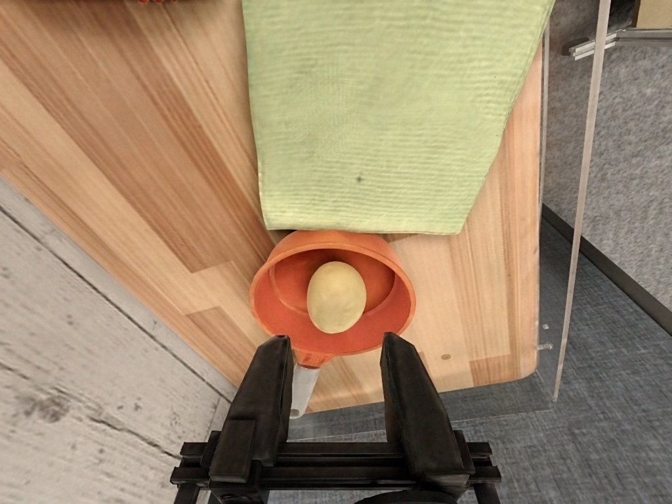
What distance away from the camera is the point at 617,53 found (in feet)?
1.939

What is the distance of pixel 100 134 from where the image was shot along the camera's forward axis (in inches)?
5.10

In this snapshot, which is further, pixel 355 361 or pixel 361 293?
pixel 355 361

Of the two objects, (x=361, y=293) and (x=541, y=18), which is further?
(x=361, y=293)

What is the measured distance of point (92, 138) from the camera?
13.1cm

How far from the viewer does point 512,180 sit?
5.39 inches

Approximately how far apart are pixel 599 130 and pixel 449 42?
853 millimetres

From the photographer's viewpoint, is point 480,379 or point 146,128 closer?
point 146,128

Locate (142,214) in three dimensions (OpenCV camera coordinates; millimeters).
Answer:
(-103, -20, 154)

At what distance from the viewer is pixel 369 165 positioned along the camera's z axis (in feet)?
0.393

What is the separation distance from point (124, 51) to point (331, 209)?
3.93 inches

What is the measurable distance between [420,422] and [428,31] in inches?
4.89

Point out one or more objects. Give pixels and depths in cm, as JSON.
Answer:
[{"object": "yellow potato", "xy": [327, 291], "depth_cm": 14.0}]

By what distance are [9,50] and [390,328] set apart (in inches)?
8.25

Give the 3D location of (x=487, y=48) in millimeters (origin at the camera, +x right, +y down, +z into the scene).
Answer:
(51, -68, 97)

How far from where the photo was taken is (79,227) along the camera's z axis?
0.525ft

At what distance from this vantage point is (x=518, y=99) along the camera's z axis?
11.7 centimetres

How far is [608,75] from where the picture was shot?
614 millimetres
